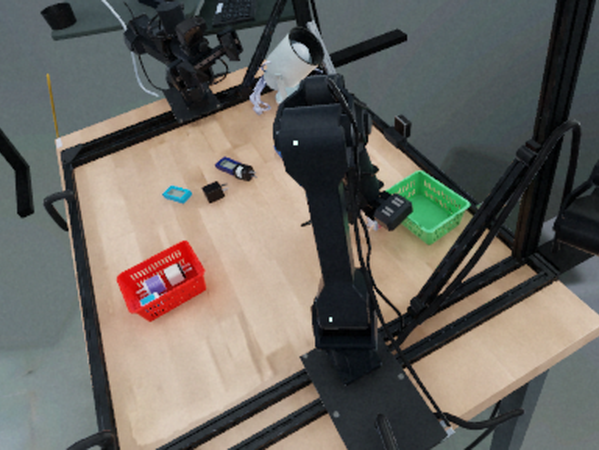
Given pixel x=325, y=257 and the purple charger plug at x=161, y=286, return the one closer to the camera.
Pixel x=325, y=257
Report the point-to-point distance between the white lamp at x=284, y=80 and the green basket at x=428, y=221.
About 22.9 in
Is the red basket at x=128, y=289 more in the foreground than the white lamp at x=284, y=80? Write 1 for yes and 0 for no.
1
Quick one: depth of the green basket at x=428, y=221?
About 36.3 in
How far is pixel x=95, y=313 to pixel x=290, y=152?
About 24.3 in
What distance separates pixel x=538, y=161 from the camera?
About 24.1 in
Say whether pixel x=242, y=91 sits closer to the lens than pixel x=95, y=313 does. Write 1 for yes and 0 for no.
0
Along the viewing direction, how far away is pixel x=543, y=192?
About 27.1 in
